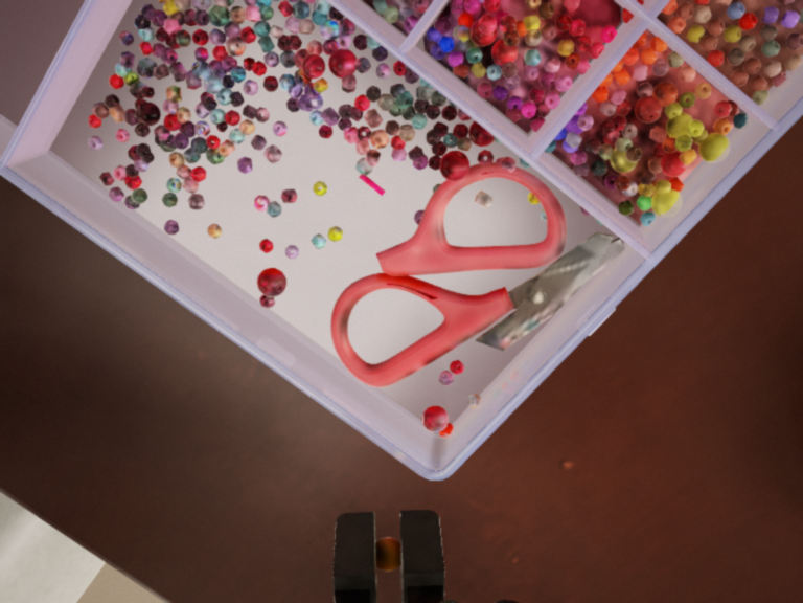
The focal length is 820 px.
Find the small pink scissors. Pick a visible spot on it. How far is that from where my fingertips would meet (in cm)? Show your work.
Where the fingertips would meet: at (388, 543), depth ~ 17.0 cm
Small pink scissors: at (451, 333), depth ~ 17.9 cm
Ahead = object depth - fingertip depth = 17.9 - 17.0 = 0.9 cm
Right of the fingertips ~ 1.4 cm
Down from the fingertips ~ -4.3 cm
Total distance = sqrt(ahead**2 + right**2 + down**2) = sqrt(0.9**2 + 1.4**2 + (-4.3)**2) = 4.6 cm
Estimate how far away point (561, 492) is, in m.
0.198
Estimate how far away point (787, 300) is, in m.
0.174
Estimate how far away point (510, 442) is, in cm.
19.5
